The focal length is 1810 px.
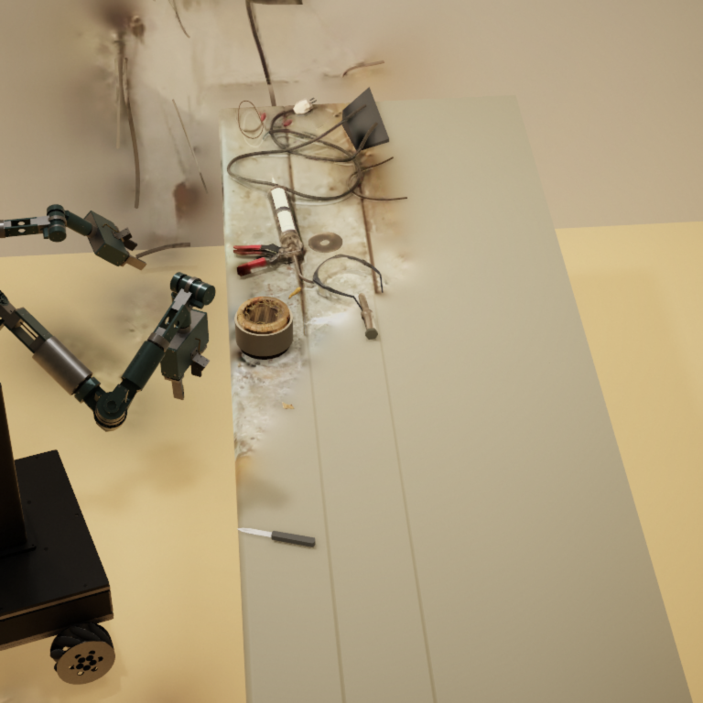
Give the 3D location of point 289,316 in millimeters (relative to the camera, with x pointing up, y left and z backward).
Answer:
(86, 150, -4388)

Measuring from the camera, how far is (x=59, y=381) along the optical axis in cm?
376.2

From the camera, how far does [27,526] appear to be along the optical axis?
186.66 inches

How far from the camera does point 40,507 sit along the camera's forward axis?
481.4 centimetres

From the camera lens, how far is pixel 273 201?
4.863 m

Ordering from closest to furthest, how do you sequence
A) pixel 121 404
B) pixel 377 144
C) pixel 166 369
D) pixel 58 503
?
pixel 121 404, pixel 166 369, pixel 58 503, pixel 377 144

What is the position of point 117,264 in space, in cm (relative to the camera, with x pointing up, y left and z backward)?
(22.9, 61.9, -478.4)

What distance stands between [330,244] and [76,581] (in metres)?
1.096

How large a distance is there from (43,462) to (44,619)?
20.74 inches

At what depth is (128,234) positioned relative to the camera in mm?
4814

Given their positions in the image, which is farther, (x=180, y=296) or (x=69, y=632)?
(x=69, y=632)

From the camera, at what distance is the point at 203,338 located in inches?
160.85

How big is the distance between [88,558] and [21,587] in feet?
0.614

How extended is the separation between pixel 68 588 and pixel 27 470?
0.466 meters

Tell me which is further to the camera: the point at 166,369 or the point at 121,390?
the point at 166,369

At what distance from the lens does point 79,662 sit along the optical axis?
15.147ft

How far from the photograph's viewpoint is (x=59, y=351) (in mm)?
3759
